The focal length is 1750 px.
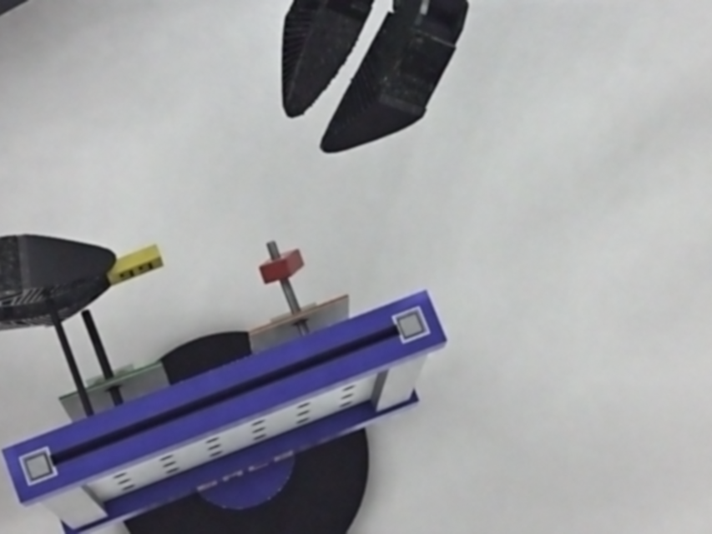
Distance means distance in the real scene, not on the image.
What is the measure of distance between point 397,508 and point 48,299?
0.876ft

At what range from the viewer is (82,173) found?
1.054 meters

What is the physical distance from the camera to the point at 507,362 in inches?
40.84

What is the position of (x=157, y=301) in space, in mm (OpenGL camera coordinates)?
(-118, -21, -1038)

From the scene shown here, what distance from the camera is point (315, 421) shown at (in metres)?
0.962

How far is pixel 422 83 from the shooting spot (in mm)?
799

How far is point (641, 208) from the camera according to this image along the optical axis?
3.488 feet

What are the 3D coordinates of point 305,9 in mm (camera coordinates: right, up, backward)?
(-24, 126, -854)

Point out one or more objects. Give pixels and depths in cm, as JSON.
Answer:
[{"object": "black hook", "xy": [66, 343], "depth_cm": 85.7}, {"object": "yellow block", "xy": [128, 264], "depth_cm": 86.5}, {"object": "red block", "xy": [285, 266], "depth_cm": 88.9}, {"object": "rail", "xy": [174, 405], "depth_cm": 79.1}]

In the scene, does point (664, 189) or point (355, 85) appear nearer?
point (355, 85)

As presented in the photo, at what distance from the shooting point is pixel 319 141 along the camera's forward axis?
1.065 meters

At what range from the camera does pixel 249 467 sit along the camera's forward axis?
95.9cm

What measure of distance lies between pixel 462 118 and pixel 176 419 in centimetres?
35.6

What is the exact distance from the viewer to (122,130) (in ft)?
3.483

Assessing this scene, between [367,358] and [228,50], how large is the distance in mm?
338

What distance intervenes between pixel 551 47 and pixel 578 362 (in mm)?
199

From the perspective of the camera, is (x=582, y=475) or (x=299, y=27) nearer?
(x=299, y=27)

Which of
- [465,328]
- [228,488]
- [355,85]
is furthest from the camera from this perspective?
[465,328]
